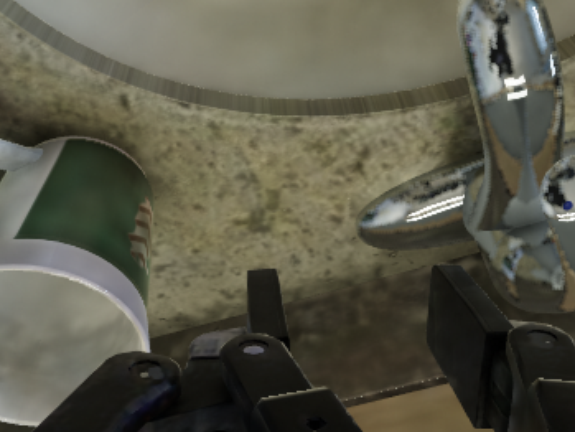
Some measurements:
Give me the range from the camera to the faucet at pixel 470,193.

36 centimetres

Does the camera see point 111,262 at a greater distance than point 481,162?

no

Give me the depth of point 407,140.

36 centimetres

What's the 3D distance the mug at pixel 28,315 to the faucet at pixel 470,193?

22 centimetres

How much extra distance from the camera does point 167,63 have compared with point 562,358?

23 centimetres

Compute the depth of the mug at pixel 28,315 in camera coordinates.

34 centimetres

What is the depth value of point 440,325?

16 centimetres

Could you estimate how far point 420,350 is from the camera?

36 centimetres

